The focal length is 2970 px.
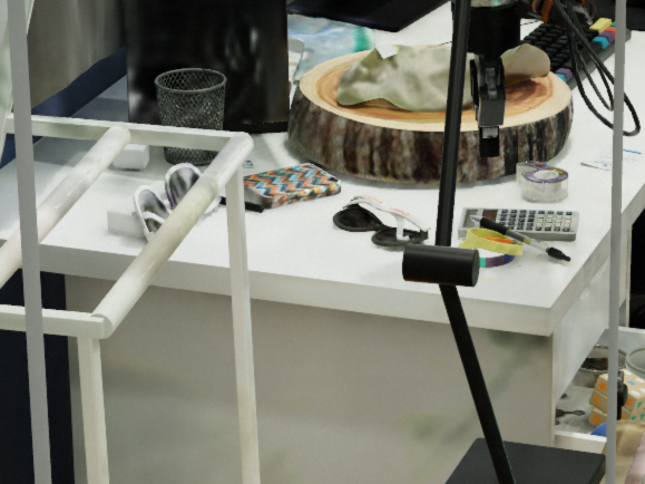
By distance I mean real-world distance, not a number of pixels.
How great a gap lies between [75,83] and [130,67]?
0.561 ft

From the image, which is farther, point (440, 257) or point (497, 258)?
point (497, 258)

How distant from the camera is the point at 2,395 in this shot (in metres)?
3.694

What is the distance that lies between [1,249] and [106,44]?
3.366 feet

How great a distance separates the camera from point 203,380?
11.242 ft

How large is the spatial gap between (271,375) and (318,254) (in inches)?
6.42

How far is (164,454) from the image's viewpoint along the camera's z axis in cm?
348.2

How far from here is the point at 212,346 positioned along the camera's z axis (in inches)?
134.08

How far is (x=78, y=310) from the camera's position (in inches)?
135.85

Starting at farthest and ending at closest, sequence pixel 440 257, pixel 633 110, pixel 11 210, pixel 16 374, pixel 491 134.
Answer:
pixel 16 374 > pixel 11 210 > pixel 491 134 > pixel 633 110 > pixel 440 257

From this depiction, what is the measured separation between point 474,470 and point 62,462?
3.956 ft

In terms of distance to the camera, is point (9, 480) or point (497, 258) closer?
point (497, 258)

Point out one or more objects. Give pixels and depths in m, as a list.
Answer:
- wire pen cup [163, 123]: 3.589 m
- grey-green cloth [406, 71]: 3.580 m

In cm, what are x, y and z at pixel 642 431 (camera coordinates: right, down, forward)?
(31.3, 18.5, 290.9)

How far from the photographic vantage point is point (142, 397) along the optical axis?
3.464 m

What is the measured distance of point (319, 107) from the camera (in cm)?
357.1

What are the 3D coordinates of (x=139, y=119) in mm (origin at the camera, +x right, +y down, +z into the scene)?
(-226, -151, 3671)

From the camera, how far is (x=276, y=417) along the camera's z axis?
3.410 meters
